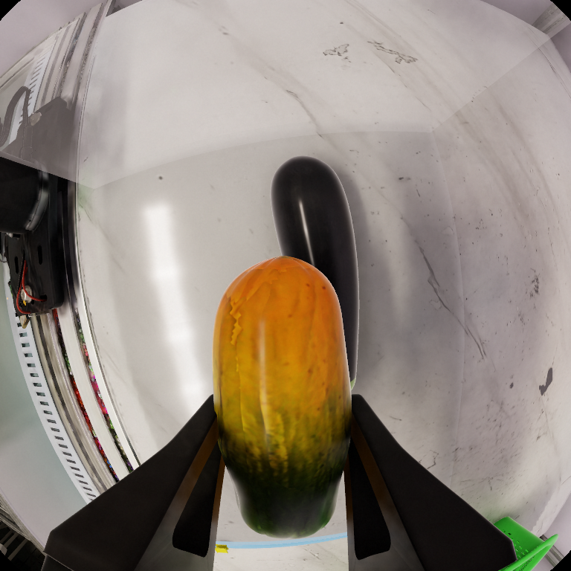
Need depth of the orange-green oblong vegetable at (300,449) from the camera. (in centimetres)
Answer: Around 6.6 centimetres.
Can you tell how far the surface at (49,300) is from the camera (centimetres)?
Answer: Around 15.4 centimetres.
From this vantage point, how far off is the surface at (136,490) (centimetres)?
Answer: Around 4.1 centimetres.
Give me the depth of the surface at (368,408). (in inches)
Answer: Around 3.2 inches.
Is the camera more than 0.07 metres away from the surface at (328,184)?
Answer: Yep.
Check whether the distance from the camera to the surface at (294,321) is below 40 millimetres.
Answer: Nope.
